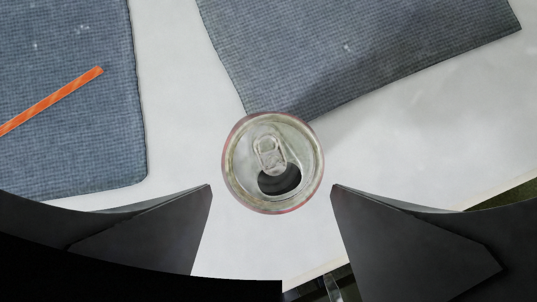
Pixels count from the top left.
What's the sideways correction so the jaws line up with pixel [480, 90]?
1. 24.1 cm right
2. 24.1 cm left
1.
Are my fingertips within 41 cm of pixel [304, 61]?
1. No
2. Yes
2.
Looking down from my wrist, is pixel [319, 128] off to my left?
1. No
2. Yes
1.
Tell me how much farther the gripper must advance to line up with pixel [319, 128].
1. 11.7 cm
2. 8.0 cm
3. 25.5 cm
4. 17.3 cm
1.
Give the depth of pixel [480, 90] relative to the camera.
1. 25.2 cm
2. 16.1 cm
1.
